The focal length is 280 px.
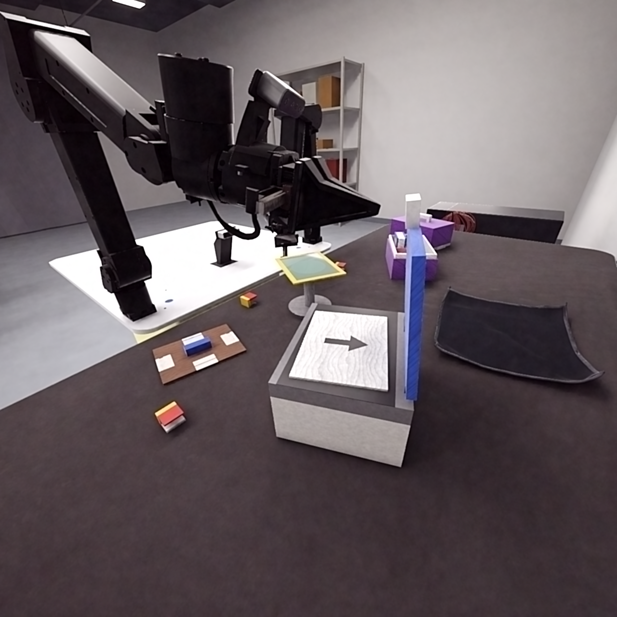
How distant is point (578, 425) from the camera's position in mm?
350

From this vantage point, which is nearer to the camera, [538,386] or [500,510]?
[500,510]

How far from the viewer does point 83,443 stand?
0.356m

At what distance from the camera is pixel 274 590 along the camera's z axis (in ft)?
0.759

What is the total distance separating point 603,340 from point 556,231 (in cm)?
89.2

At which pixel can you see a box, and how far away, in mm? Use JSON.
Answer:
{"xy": [308, 420], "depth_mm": 316}

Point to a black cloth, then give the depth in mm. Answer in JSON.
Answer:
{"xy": [540, 348], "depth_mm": 471}

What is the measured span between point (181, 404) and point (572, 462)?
0.490 metres

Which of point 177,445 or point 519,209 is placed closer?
point 177,445

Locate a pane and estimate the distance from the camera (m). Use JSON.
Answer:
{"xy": [300, 266], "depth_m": 0.567}

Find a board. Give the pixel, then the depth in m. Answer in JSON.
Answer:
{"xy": [181, 355], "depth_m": 0.493}

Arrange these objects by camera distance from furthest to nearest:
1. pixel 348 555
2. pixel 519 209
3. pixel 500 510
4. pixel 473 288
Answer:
pixel 519 209, pixel 473 288, pixel 500 510, pixel 348 555

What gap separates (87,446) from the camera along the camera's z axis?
0.352 metres

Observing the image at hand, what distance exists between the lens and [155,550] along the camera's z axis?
258 millimetres

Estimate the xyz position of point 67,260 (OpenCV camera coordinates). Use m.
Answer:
(-0.823, -0.166, 0.951)

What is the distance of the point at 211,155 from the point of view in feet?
0.860

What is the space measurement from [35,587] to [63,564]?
0.064 ft

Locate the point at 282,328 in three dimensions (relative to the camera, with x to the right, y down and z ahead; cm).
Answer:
(-5.3, 4.0, 56.1)

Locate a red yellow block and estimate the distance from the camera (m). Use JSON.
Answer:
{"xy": [168, 417], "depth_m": 0.361}

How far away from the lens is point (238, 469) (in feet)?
1.048

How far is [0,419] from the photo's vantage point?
394mm

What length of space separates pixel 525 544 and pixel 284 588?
0.217 m
